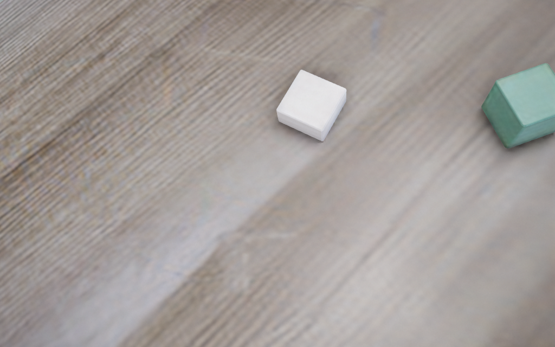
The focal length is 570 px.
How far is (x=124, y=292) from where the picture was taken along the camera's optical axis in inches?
12.11

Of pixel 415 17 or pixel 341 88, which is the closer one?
pixel 341 88

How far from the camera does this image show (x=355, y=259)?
303mm

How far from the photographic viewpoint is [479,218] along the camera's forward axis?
304 millimetres

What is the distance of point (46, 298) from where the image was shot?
0.31 meters

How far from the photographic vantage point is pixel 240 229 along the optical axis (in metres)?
0.31

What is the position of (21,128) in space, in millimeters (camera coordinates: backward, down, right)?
(-349, -27, -156)

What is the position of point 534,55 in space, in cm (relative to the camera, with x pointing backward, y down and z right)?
(-33.5, -6.9, 15.1)

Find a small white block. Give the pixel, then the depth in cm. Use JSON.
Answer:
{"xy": [308, 95], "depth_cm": 32.1}

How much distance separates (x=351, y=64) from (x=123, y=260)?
17.5 centimetres

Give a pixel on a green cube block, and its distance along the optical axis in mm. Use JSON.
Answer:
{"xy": [515, 103], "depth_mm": 293}

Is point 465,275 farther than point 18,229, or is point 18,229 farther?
point 18,229

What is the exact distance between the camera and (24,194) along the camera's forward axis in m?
0.33

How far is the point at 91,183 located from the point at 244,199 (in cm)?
9.1

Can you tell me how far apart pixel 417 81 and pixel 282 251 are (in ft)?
0.42

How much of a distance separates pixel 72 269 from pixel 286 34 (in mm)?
187

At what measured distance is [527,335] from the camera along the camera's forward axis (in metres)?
0.28

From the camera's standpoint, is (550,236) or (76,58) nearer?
(550,236)

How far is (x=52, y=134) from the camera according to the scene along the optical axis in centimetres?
34.6
